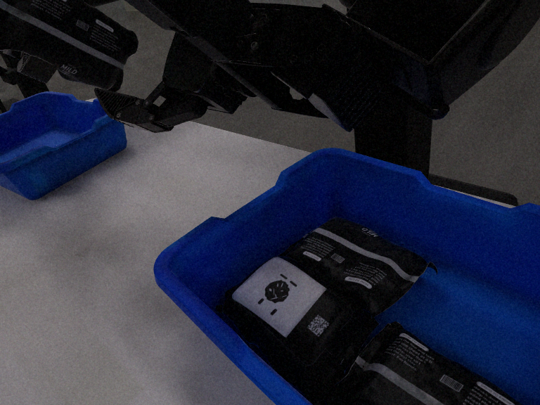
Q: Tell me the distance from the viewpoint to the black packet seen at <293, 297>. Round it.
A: Close to 32 cm.
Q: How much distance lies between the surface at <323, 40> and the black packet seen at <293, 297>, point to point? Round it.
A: About 20 cm apart.
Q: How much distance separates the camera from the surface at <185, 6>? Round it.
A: The surface at <185, 6> sits about 21 cm away.
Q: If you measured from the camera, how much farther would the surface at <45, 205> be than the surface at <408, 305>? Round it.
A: The surface at <45, 205> is farther by 26 cm.
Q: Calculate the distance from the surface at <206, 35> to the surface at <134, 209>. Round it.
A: approx 36 cm
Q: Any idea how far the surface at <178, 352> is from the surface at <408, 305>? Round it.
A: Looks like 20 cm.
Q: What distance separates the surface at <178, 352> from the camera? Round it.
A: I'd estimate 34 cm.
